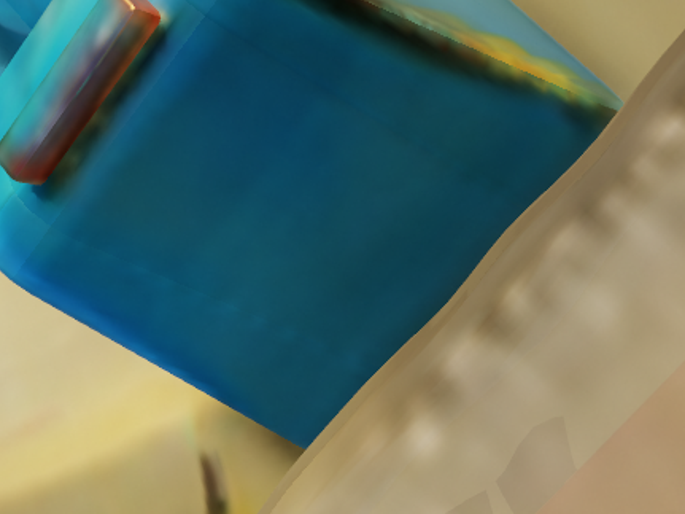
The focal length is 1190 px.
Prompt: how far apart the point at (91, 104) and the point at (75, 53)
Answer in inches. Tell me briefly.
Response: 0.3 inches or so.

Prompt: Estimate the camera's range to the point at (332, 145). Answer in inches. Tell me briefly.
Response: Somewhere near 6.4 inches.

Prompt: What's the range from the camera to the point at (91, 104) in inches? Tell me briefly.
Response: The point at (91, 104) sits about 5.8 inches away.

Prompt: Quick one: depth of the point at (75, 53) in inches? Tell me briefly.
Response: 5.7 inches.

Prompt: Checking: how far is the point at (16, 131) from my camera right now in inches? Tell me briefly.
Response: I'd say 5.8 inches.

